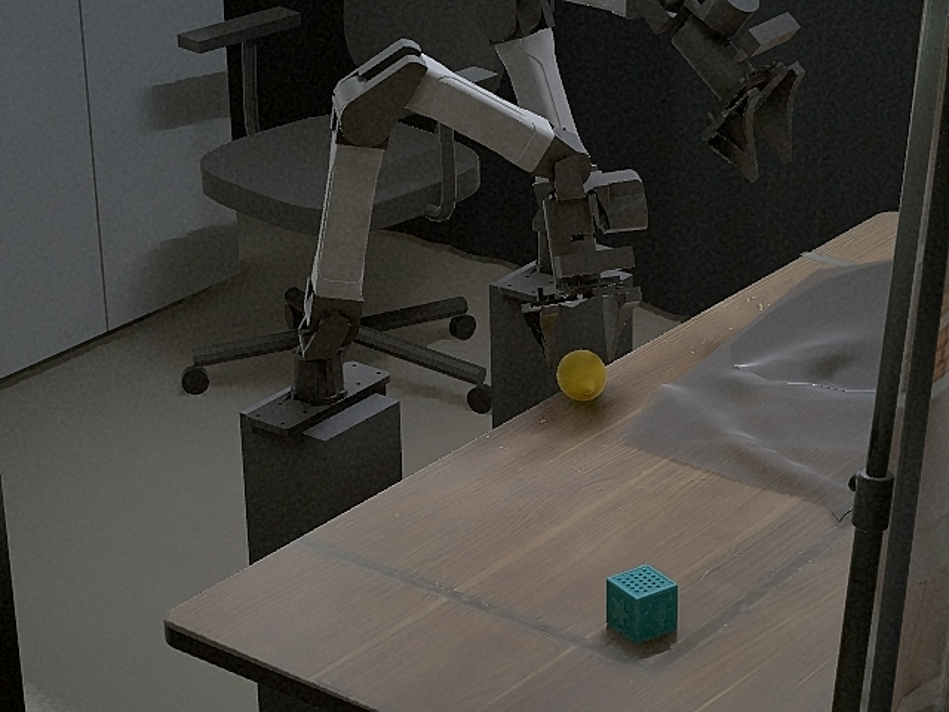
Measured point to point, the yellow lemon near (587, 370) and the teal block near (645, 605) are 0.6 m apart.
